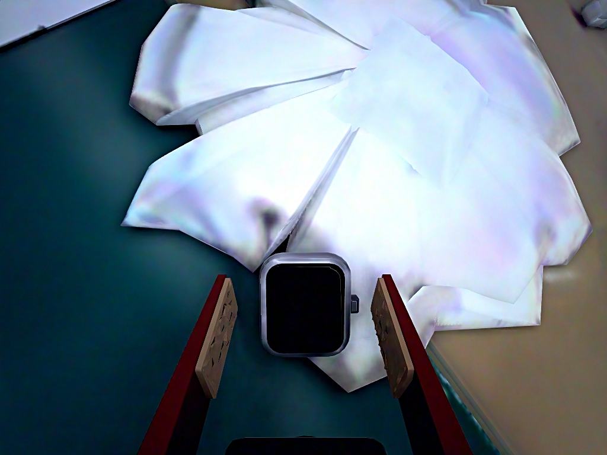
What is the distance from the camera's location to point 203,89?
0.13 m

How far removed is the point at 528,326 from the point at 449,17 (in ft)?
0.65

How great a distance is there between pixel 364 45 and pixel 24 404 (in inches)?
9.24

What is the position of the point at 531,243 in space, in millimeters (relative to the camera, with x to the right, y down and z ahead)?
(139, 10, 154)

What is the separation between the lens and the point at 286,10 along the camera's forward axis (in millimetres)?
148

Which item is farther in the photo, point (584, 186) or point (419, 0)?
point (584, 186)

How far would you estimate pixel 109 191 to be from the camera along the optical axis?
13.2 cm

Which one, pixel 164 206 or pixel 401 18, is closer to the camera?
pixel 164 206

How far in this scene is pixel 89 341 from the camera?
0.12 m

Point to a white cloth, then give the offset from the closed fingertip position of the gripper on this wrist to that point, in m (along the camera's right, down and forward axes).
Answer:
(408,103), offset (0.050, -0.090, 0.006)

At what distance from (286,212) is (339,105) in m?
0.06

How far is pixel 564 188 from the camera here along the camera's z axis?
0.16 meters

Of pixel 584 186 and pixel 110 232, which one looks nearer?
pixel 110 232

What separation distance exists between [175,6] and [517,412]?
0.31 meters

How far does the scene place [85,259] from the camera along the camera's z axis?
12.4 centimetres

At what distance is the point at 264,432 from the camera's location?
0.407 ft

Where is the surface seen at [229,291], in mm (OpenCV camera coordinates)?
(-31, 27, 106)

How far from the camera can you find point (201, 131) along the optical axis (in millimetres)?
138
